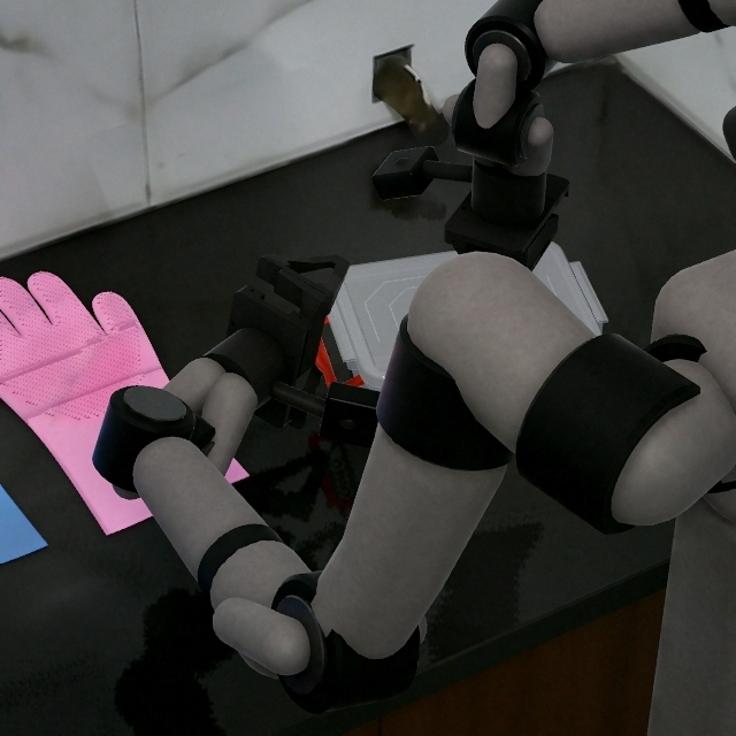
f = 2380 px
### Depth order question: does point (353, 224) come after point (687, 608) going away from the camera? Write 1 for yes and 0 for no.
1

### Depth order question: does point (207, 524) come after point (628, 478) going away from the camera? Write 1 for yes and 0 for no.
1

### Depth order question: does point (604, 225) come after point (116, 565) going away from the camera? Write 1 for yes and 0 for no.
1

